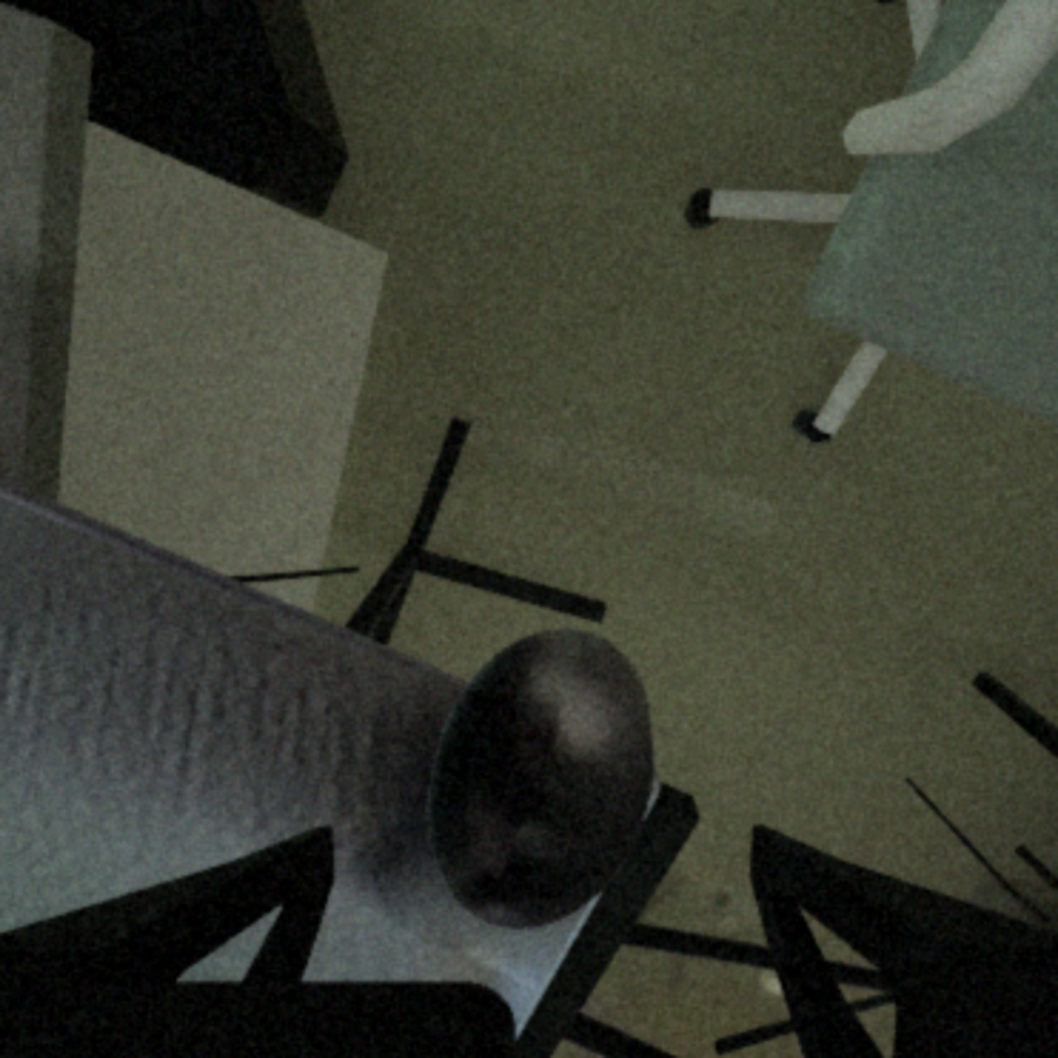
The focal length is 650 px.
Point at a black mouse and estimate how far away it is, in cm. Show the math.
Location: (543, 705)
Edges: (540, 633), (540, 926)
Size in the image = 926 − 633 = 293 px
Physical size ≈ 8.5 cm
Depth = focal length × physical size / size in the image = 650 × 8.5 / 293 = 18.9 cm
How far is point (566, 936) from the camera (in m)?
0.224
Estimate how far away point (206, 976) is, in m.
0.228
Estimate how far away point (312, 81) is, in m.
0.810
